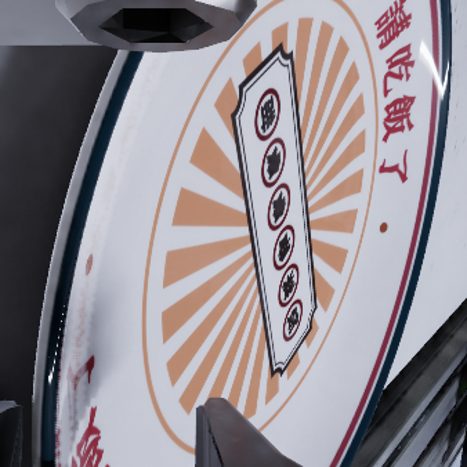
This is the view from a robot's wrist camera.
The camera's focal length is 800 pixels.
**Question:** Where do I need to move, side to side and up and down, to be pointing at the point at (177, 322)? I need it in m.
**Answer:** right 0.011 m, then up 0.004 m

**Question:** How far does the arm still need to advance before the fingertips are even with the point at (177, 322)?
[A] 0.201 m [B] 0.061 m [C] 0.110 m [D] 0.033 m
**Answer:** D

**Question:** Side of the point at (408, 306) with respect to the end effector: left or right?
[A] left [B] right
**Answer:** B

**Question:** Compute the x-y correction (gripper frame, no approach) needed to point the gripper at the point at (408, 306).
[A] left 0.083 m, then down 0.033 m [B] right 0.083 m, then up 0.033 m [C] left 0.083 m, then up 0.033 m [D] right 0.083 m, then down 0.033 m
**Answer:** D

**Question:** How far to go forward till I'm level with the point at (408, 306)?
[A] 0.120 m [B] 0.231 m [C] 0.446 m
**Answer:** A

